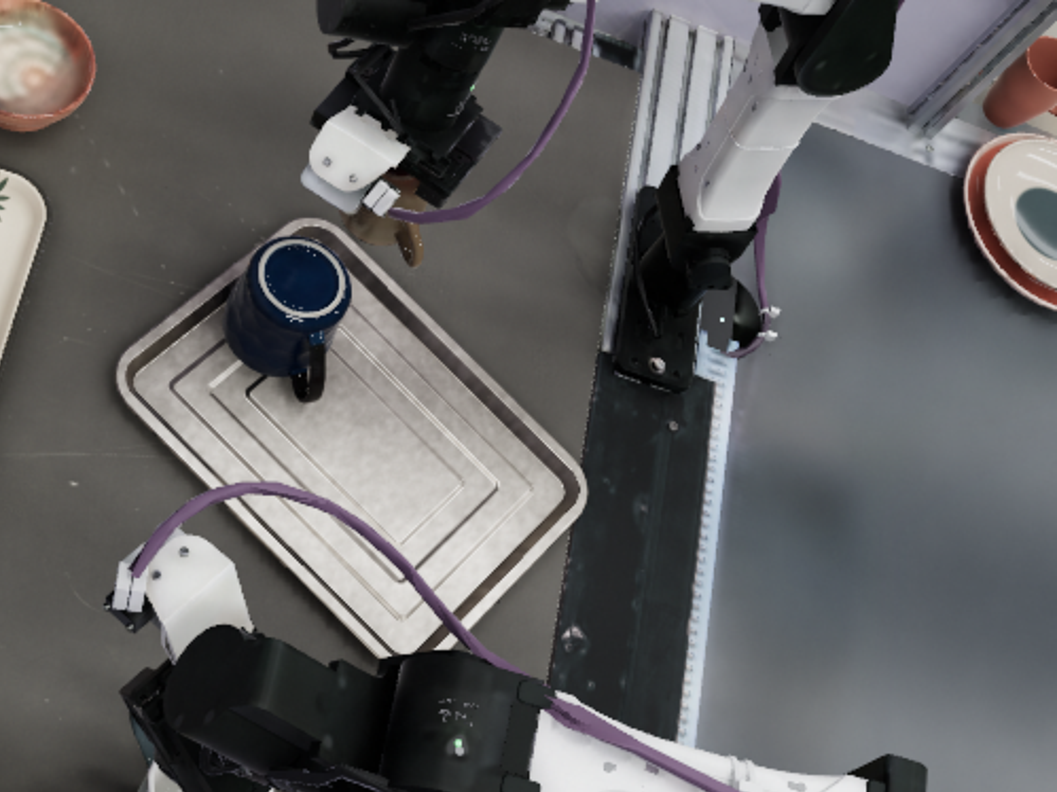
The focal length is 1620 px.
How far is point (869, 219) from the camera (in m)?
1.577
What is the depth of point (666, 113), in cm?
154.8
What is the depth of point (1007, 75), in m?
1.630
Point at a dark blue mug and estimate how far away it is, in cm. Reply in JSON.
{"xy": [293, 297], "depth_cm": 124.7}
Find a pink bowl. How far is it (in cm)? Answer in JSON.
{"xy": [7, 60], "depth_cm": 132.3}
